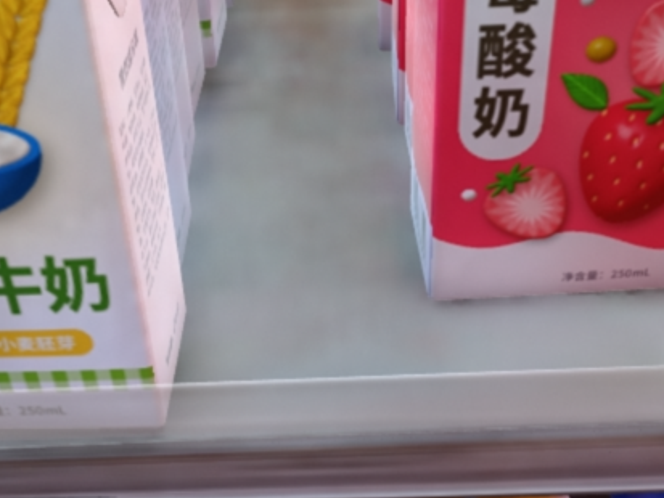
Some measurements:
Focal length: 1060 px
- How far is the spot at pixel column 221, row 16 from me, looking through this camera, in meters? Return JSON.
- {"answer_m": 0.368}
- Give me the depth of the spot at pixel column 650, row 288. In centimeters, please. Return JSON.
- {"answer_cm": 25.7}
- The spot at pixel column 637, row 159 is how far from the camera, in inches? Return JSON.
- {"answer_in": 9.2}
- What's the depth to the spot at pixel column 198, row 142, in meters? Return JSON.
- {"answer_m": 0.320}
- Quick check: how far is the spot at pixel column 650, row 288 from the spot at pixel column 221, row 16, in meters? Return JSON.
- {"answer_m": 0.184}
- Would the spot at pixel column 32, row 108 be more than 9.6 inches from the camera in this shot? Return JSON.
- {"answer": false}
